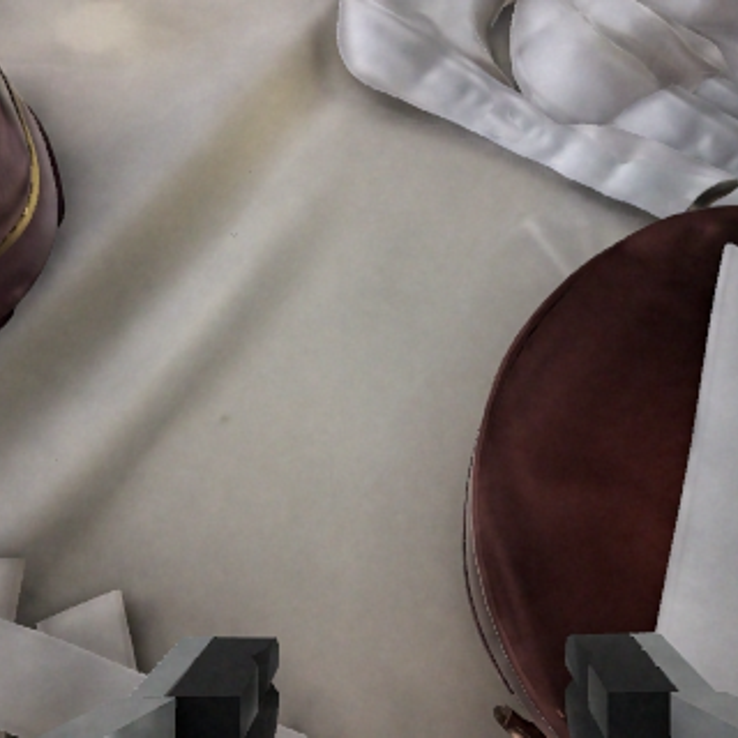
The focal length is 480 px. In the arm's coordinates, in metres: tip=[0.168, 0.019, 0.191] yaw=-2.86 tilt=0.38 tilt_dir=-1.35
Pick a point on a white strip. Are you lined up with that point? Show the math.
White strip: at (729, 515)
Spot straight below the gripper: (409, 610)
Gap right in the image ≈ 0.096 m
Gap up in the image ≈ 0.032 m
Image right, in the arm's axes = (cos(yaw), sin(yaw)) = (cos(-2.86), sin(-2.86)) = (-0.961, -0.278)
Image up, in the arm's axes = (-sin(yaw), cos(yaw)) = (0.278, -0.961)
Move = gap right × image right + gap up × image up = 0.096 × (-0.961, -0.278) + 0.032 × (0.278, -0.961) = (-0.083, -0.057) m
Target = tip + move = (0.168, 0.019) + (-0.083, -0.057) = (0.085, -0.038) m
Length of the move = √((-0.083)² + (-0.057)²) = 0.101 m
Lined up (within 0.02 m)? 0.101 ≥ 0.02, so no
